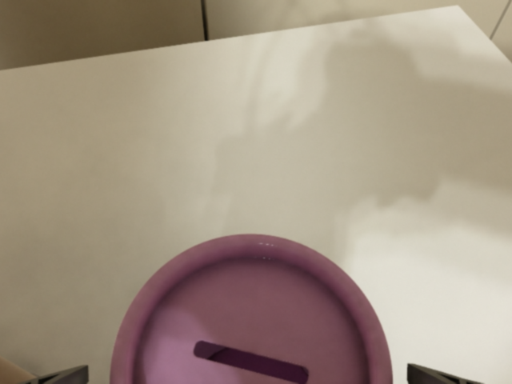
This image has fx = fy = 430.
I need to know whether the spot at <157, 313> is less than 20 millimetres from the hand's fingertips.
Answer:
no
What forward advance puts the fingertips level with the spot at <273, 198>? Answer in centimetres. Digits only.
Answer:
16.3
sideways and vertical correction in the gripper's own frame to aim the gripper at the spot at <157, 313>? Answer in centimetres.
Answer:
left: 2.6; up: 1.0
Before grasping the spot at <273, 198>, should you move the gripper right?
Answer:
yes
